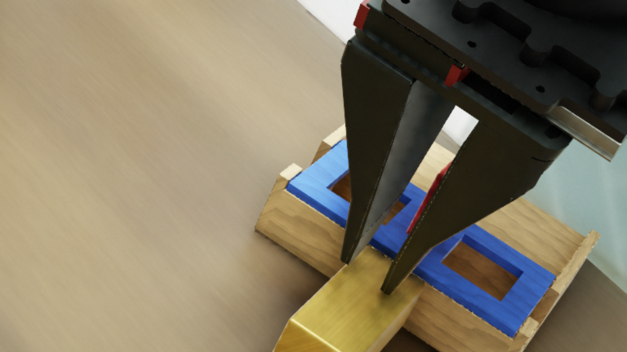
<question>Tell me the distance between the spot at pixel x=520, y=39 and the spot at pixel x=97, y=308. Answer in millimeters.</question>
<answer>137</answer>
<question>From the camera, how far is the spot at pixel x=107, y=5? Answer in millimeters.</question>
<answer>531</answer>
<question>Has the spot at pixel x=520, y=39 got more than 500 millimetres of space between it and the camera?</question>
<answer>No.</answer>
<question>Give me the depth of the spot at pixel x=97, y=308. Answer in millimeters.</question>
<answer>397</answer>
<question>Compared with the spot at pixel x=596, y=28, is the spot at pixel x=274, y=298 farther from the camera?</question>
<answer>Yes.</answer>
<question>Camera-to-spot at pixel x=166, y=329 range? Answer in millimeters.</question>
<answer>401</answer>
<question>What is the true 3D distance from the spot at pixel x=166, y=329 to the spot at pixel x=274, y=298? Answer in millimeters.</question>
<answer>42</answer>
